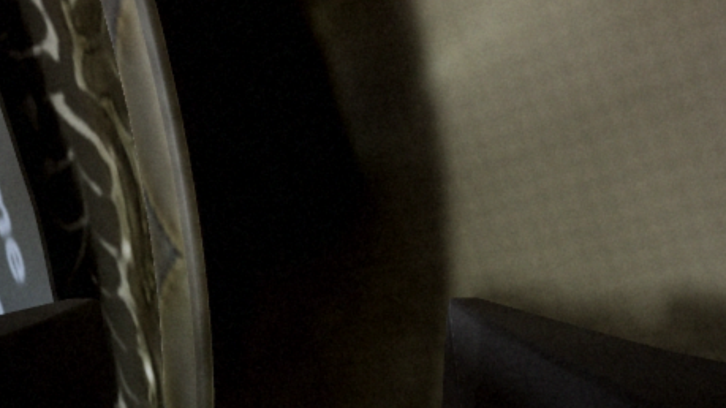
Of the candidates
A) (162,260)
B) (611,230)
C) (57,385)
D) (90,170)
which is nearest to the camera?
(57,385)

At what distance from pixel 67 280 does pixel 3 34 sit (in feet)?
0.128

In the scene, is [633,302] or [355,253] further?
[355,253]

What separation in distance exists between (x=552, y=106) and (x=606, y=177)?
11 mm

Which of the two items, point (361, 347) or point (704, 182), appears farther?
point (361, 347)

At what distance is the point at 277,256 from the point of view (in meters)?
0.162

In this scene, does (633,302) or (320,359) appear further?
(320,359)

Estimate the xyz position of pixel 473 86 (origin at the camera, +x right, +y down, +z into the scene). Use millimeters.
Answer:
(14, -15, 135)

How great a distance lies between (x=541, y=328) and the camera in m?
0.068

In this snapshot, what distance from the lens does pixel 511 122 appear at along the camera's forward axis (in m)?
0.134

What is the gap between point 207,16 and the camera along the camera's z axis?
15.5 centimetres

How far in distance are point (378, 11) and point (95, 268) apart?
5.8 centimetres

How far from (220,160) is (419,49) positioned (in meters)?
0.040

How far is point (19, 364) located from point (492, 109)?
0.082 metres

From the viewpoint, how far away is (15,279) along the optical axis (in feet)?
0.525

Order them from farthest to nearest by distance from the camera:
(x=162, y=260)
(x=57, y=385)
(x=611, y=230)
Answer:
(x=611, y=230) → (x=162, y=260) → (x=57, y=385)

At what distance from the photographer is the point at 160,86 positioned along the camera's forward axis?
100 mm

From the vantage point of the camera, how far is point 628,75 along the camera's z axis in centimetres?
12.4

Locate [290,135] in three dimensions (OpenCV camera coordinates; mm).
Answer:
(-10, -10, 153)

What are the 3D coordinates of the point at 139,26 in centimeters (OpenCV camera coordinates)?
(-2.1, -1.7, 9.9)

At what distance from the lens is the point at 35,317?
73 mm

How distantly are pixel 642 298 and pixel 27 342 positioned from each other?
3.35 inches

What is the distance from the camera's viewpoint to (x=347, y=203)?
15.2 centimetres
